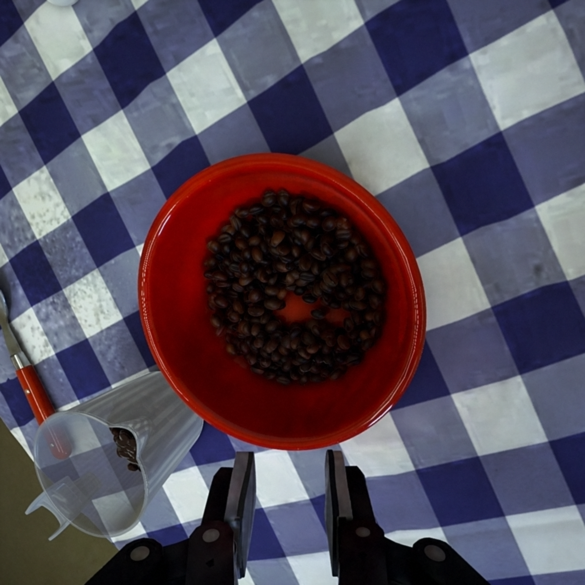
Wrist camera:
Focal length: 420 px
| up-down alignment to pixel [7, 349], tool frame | down by 28mm |
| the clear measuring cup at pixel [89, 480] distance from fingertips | 194mm |
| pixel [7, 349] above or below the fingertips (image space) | above |
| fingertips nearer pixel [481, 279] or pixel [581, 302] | pixel [481, 279] |
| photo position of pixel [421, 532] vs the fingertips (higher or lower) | lower |
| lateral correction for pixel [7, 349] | left by 250mm |
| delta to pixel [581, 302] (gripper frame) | right by 158mm; up by 48mm; forward by 78mm |
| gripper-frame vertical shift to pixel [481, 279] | up by 57mm |
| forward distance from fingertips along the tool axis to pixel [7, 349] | 207mm |
